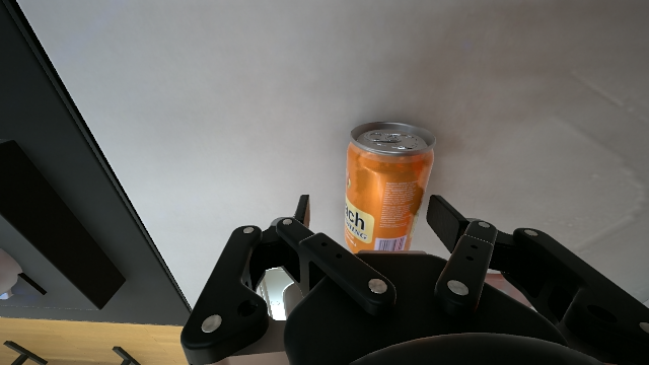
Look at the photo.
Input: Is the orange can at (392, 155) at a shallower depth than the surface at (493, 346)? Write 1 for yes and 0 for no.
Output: 0
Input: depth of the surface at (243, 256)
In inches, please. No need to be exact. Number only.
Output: 4
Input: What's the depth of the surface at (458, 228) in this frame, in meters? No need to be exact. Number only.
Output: 0.12
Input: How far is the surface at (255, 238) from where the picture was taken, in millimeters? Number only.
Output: 103
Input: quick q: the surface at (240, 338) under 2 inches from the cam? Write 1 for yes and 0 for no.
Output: 0
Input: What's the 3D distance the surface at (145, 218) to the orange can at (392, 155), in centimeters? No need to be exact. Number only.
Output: 25
